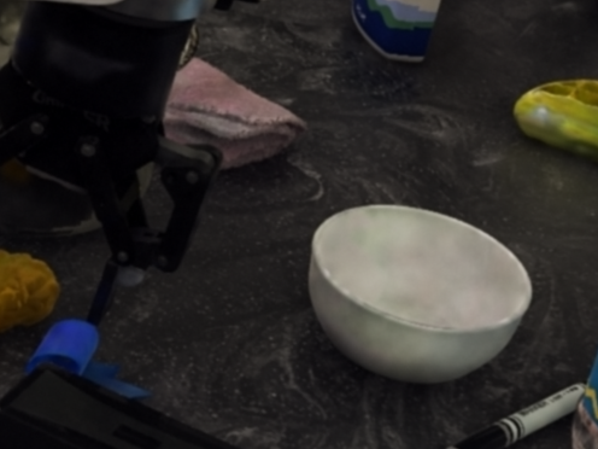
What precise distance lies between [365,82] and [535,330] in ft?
0.927

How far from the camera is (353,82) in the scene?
1.270 m

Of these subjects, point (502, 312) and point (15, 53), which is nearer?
point (15, 53)

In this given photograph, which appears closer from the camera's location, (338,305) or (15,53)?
(15,53)

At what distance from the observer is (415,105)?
1.261m

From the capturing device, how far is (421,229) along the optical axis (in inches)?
40.76

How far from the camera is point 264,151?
1.147 metres

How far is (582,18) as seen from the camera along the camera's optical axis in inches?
57.26

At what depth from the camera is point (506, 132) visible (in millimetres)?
1256

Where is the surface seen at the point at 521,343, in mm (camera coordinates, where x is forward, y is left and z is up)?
(1036, -119, -64)

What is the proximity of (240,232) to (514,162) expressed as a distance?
23.0 cm

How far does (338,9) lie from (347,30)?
0.035 meters

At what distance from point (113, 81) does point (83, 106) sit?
0.059 feet

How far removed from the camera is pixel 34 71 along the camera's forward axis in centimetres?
84.8

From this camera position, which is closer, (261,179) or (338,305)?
(338,305)

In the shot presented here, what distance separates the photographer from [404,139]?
47.82 inches

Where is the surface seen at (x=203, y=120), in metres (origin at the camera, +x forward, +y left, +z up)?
(1.122, 0.056, 0.061)
